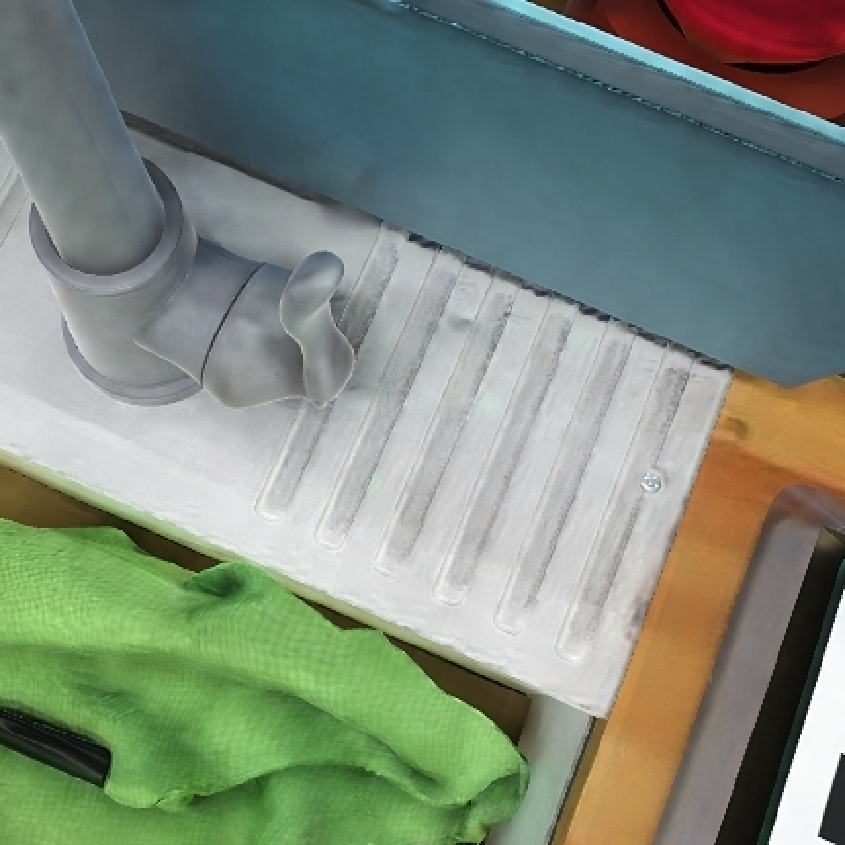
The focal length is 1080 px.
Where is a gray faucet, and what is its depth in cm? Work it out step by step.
Position in the image: (61, 114)
Edges: (6, 146), (111, 91)
Span in pixels = √((111 − 6)² + (146 − 91)²) = 119 px
True span ≈ 2.1 cm
Distance from the camera = focal length × true span / span in pixels = 1080 × 2.1 / 119 = 19.1 cm
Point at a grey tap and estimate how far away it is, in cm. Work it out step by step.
Position in the image: (257, 341)
Edges: (279, 266), (279, 398)
Span in pixels = 398 − 266 = 132 px
True span ≈ 3.2 cm
Distance from the camera = focal length × true span / span in pixels = 1080 × 3.2 / 132 = 26.2 cm
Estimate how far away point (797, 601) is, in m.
0.28
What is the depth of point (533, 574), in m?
0.30
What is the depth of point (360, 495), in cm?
30.6
